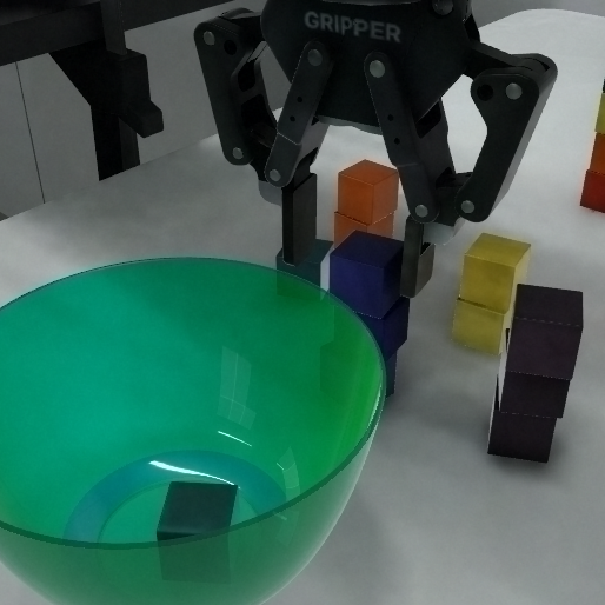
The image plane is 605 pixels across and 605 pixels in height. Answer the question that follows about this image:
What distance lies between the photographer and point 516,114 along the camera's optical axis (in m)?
0.294

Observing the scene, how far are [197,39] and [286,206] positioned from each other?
0.250ft

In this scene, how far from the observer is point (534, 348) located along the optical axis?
325 mm

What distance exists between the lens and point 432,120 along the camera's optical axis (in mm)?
337

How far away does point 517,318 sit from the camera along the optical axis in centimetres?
32.0

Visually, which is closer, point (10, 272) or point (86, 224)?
point (10, 272)

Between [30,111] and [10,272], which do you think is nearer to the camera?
[10,272]

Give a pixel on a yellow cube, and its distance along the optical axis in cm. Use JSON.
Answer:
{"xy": [505, 259], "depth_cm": 40.6}

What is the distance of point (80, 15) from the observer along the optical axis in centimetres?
60.7

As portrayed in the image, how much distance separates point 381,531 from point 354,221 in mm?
212

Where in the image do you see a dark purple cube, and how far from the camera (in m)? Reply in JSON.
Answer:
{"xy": [539, 313], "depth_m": 0.322}

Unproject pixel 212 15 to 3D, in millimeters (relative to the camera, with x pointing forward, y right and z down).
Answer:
(1371, -143, -455)

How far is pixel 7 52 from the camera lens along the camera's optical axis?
0.574m

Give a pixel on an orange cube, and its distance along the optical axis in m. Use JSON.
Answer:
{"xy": [357, 191], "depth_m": 0.486}

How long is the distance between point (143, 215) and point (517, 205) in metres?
0.246

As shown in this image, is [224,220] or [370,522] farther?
[224,220]

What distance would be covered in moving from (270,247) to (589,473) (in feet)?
0.789

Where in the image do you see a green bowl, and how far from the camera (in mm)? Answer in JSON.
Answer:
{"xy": [111, 363], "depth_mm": 354}

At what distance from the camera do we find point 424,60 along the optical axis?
11.96 inches

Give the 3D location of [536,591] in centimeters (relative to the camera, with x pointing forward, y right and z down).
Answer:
(30.9, 8.5, 10.5)

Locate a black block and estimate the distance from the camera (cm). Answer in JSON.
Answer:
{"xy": [522, 444], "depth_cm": 36.1}

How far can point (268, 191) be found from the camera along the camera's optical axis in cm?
36.9
